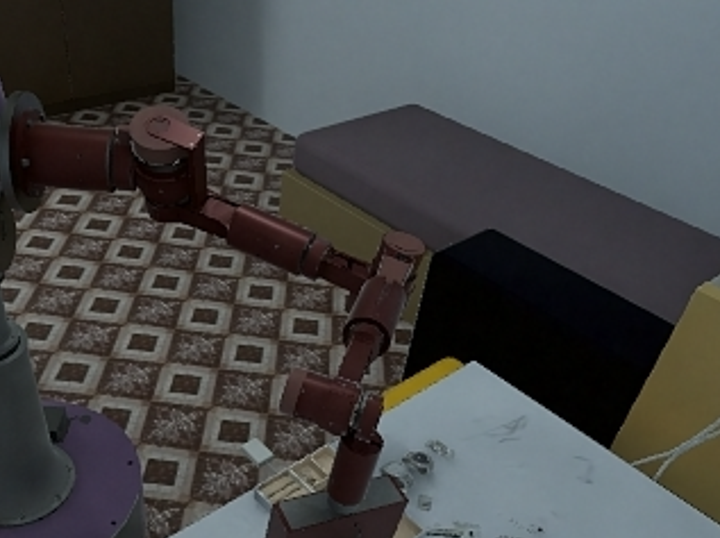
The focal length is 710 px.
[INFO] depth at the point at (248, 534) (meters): 0.98
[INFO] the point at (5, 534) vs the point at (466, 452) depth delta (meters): 0.21
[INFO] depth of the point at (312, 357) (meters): 2.52
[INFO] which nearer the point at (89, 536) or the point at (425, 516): point at (425, 516)
